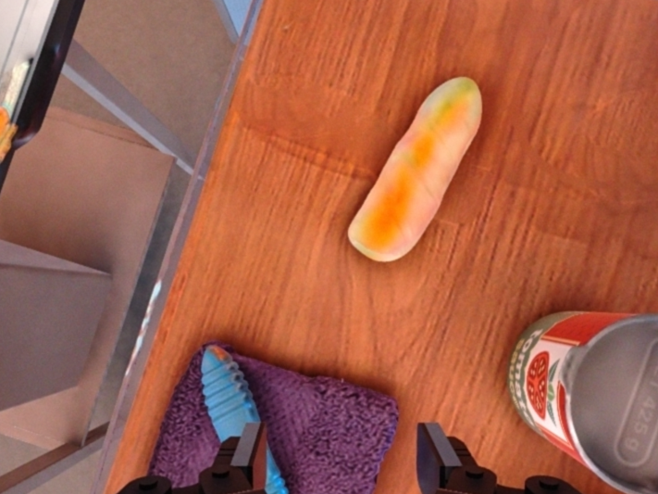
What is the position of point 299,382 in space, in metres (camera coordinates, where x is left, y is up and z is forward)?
(0.014, -0.066, 0.284)

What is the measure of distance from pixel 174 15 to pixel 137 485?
106.2 centimetres

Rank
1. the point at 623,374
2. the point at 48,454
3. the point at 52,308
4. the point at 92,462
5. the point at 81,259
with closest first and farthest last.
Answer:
1. the point at 623,374
2. the point at 52,308
3. the point at 48,454
4. the point at 81,259
5. the point at 92,462

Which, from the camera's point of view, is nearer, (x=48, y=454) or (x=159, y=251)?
(x=48, y=454)

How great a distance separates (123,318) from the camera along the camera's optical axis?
84.9 cm

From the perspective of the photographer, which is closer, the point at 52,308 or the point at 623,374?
the point at 623,374

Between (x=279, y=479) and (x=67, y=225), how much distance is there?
0.710m

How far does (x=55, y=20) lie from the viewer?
1.062ft

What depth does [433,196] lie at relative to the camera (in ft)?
0.915

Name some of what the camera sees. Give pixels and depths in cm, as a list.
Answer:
- fork [219,394]: 27.0 cm
- bread [408,204]: 27.6 cm

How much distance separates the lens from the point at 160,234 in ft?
3.394

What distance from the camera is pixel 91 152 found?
2.852 ft

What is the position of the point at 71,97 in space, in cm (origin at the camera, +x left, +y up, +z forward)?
(46.7, 27.1, 106.2)

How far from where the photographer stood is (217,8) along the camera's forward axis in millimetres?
935

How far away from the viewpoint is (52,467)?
750 mm

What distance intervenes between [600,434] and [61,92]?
1.088 metres

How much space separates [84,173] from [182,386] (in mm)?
675

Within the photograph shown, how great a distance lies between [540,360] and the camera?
9.81 inches
